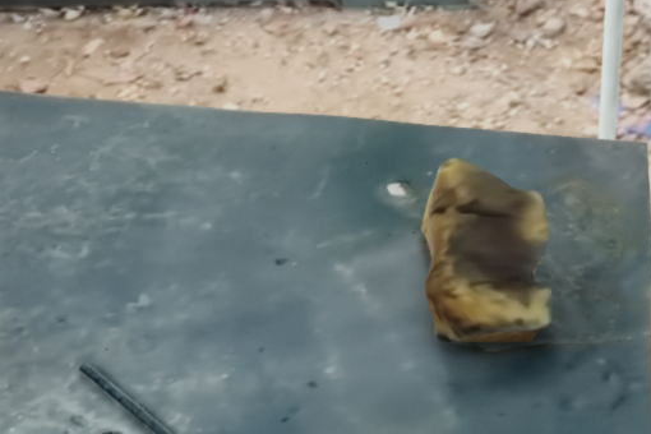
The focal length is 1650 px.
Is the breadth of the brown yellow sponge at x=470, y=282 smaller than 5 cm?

no

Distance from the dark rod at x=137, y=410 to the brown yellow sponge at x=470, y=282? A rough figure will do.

Looks like 25 cm.

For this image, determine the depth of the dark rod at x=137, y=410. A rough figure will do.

Roughly 114 cm from the viewpoint.

